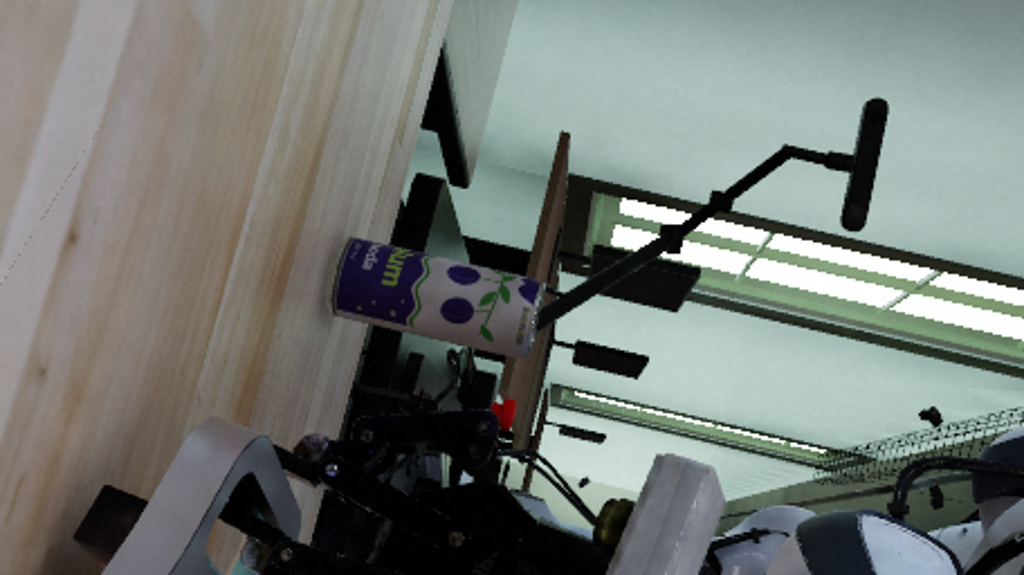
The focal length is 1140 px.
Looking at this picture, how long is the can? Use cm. 13cm.
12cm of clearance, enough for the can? Yes.
